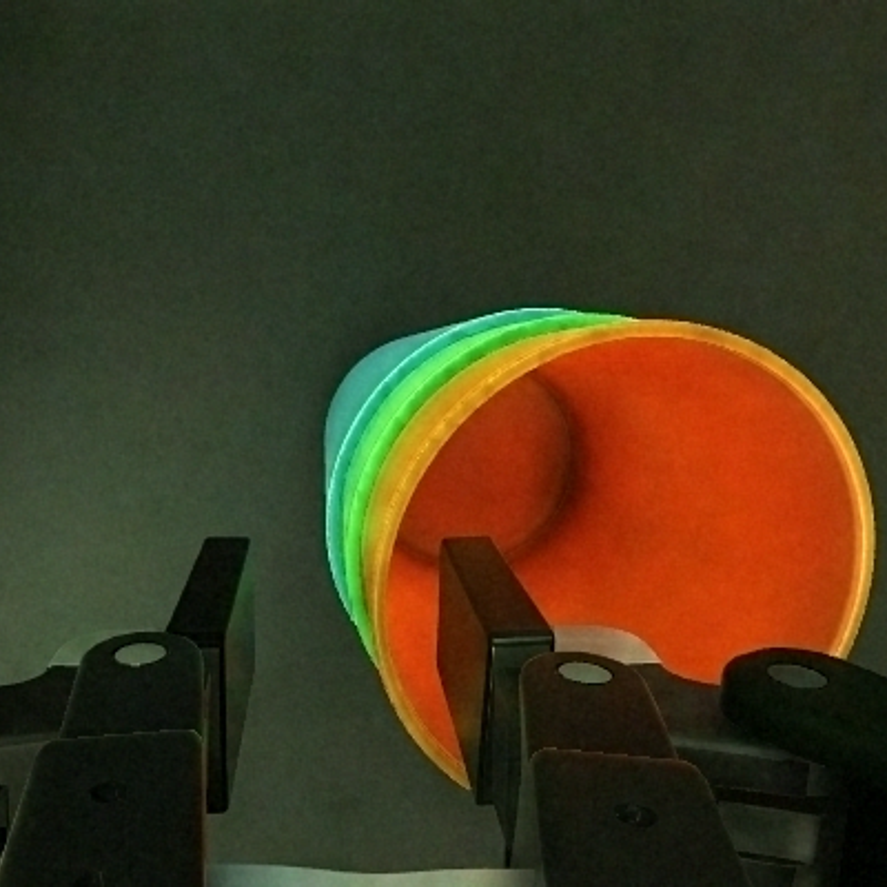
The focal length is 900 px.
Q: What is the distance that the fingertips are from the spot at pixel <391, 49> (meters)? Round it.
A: 0.16
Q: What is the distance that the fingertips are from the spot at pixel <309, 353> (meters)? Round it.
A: 0.12
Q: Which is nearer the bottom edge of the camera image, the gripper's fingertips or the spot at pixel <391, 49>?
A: the gripper's fingertips
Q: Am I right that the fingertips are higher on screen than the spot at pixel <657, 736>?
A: yes
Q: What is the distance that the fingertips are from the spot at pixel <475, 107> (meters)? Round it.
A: 0.16
